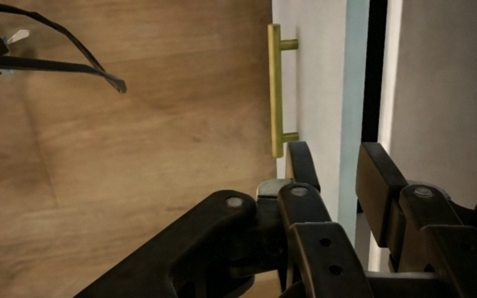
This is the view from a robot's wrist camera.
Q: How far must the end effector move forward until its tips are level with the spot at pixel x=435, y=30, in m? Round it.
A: Estimated 0.13 m.
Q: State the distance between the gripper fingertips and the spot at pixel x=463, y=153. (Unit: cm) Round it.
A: Around 19 cm, I'd say.
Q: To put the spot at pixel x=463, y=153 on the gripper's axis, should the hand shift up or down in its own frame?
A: In the gripper's frame, the vertical direction toward the spot at pixel x=463, y=153 is down.
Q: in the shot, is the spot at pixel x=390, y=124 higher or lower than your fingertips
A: In the shot, the spot at pixel x=390, y=124 appears higher than the fingertips.
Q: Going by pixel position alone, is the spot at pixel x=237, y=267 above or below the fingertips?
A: In the picture, the spot at pixel x=237, y=267 is below the fingertips.
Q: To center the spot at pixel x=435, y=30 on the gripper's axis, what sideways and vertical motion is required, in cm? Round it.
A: To line the gripper up with the spot at pixel x=435, y=30 in its own frame, it should move 8 cm right and 3 cm up.
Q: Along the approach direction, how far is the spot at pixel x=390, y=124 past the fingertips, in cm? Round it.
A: 13 cm.
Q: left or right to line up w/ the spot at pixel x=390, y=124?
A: Going by the photo, right.
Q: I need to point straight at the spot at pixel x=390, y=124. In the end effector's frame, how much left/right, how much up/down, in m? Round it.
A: The sideways and vertical offset from the gripper's axis to the spot at pixel x=390, y=124 is 0.06 m right and 0.03 m down.
